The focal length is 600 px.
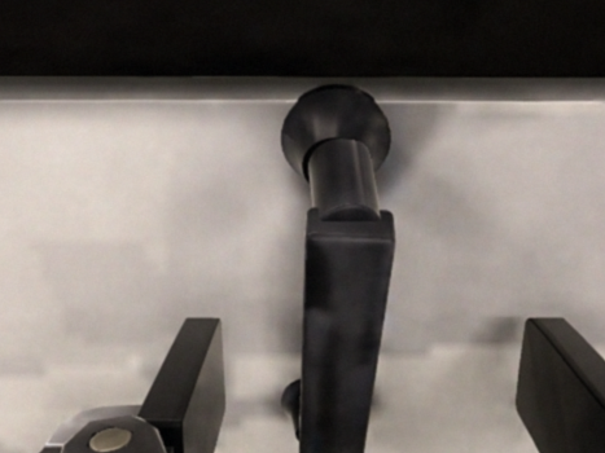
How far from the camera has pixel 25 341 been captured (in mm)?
143

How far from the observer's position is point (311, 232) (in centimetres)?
8.1

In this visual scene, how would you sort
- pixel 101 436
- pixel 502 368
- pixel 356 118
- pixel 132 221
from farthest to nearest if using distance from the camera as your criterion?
pixel 502 368, pixel 132 221, pixel 356 118, pixel 101 436

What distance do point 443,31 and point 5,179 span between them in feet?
0.279

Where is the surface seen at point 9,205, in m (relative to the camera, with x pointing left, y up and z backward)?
(0.058, 0.004, -0.119)

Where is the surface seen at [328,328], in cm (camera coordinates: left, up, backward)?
(-0.4, -1.6, -9.1)

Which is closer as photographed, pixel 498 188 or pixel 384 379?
pixel 498 188

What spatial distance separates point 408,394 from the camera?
14.8 centimetres

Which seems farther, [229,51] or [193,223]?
[193,223]

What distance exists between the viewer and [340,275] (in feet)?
0.275

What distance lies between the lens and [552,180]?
110mm

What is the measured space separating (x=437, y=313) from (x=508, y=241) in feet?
0.078

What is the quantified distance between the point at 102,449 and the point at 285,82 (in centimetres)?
6.8

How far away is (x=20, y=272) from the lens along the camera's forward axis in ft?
0.427

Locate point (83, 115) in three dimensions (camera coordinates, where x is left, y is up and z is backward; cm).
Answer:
(3.9, 2.0, -10.7)

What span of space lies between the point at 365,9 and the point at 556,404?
0.072 m

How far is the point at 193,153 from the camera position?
110 mm

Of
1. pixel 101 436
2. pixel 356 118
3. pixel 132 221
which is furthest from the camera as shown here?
pixel 132 221

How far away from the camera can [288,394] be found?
0.148 m

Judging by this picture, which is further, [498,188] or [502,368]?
[502,368]

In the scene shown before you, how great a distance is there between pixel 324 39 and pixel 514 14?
0.093ft

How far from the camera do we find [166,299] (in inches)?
5.23
